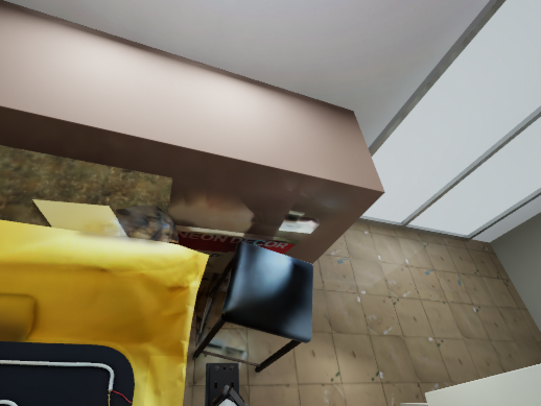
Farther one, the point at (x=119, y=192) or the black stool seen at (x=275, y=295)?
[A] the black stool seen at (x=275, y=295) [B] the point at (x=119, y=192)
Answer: [A]
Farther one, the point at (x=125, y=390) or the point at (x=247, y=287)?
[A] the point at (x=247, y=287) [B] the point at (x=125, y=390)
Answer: [A]
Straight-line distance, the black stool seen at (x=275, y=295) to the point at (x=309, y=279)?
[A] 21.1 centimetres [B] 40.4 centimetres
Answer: [A]
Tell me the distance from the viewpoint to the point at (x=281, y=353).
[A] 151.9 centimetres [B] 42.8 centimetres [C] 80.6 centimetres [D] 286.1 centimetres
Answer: [A]
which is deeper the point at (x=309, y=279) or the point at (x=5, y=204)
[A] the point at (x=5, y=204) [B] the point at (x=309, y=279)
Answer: [B]
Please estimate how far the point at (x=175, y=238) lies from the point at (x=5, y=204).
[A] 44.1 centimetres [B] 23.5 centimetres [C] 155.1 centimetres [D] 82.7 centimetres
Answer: [A]
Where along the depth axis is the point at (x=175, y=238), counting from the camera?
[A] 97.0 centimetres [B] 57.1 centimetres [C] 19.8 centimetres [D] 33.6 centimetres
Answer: [A]
